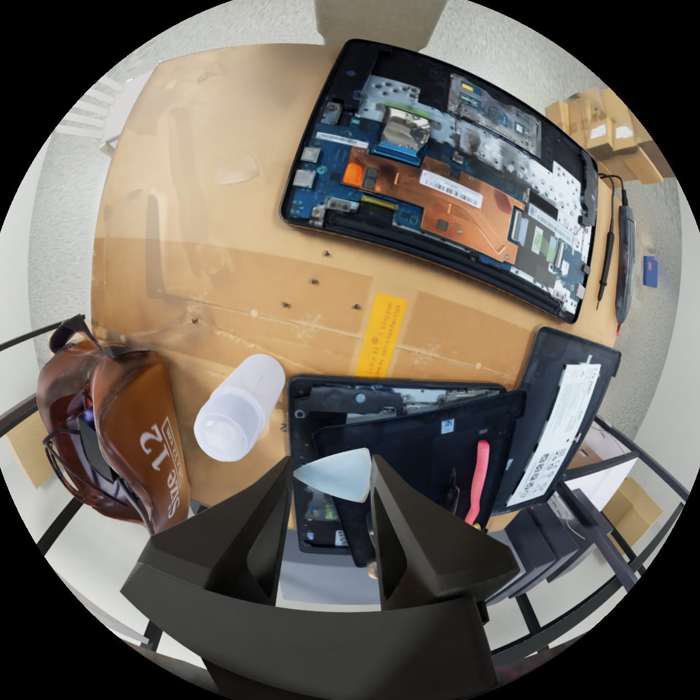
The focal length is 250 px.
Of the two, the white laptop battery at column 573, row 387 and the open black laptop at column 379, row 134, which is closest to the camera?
open black laptop
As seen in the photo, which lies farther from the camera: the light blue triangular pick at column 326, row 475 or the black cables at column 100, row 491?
black cables
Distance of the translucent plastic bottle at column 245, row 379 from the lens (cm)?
15.3
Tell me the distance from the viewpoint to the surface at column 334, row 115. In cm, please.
13.3
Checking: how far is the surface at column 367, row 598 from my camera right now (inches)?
16.6
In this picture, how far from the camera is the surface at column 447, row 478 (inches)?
9.2
